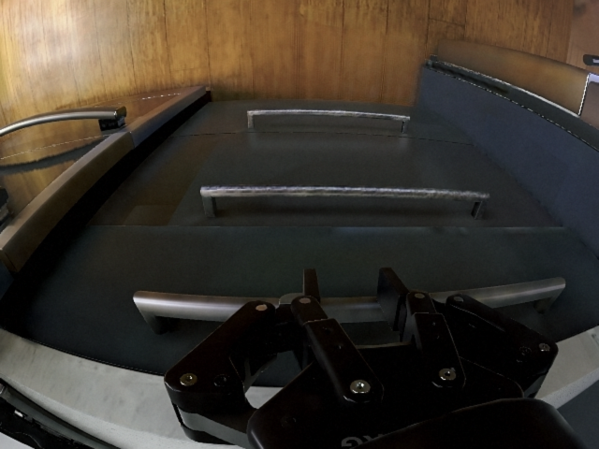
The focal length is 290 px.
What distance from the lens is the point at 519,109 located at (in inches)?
15.29

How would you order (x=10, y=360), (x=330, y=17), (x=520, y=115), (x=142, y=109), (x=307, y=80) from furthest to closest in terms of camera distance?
1. (x=307, y=80)
2. (x=330, y=17)
3. (x=142, y=109)
4. (x=520, y=115)
5. (x=10, y=360)

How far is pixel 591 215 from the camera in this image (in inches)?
9.89

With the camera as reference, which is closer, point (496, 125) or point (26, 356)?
point (26, 356)

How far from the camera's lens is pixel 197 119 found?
631 mm

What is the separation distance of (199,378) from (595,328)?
0.318 m

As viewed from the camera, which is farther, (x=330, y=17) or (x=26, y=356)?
(x=330, y=17)

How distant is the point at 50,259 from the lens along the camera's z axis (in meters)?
0.230

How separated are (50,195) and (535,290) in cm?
48.3

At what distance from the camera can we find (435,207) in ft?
1.087

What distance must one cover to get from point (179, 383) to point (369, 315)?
0.401 feet

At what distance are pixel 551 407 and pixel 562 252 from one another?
13.80 inches

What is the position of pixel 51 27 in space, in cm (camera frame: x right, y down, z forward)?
(-92.4, -73.2, 59.2)

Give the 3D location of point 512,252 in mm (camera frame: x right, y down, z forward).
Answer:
(232, 30, 252)

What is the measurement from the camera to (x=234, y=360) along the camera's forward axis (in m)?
0.088

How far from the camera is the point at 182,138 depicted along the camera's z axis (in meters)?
0.519

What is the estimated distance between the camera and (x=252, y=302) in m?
0.117
